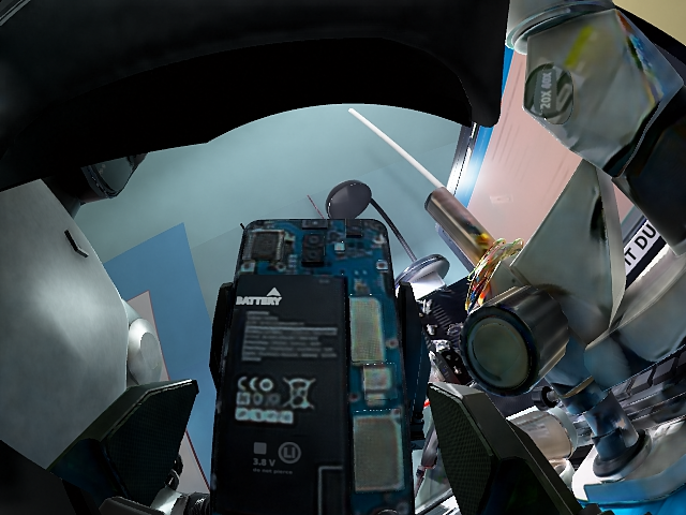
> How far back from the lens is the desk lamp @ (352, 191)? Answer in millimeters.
486 millimeters
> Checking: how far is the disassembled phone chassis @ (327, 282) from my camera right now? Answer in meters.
0.139 meters
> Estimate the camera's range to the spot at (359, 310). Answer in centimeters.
13.2 centimeters
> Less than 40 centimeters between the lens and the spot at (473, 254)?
yes
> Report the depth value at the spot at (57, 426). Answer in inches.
3.7 inches
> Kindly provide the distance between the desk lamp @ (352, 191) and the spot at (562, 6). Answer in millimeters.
412 millimeters
